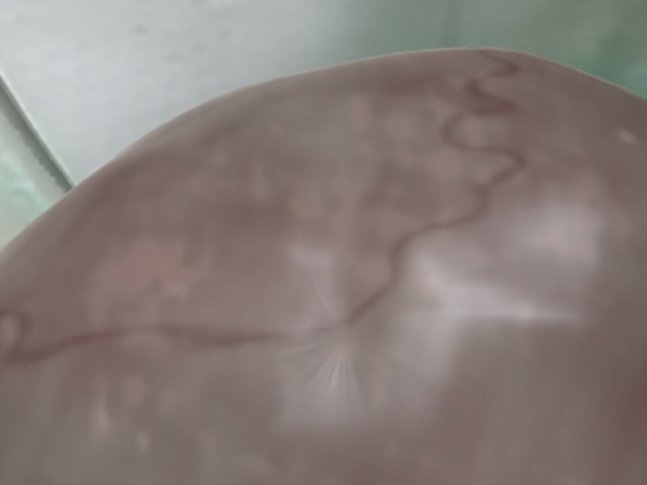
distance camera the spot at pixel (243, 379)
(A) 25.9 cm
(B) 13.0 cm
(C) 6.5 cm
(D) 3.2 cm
B
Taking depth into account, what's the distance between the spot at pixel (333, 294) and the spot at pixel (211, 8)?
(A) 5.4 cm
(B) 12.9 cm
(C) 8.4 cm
C
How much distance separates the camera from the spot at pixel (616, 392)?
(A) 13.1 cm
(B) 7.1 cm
A
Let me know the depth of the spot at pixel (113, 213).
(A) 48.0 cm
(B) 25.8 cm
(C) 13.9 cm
C
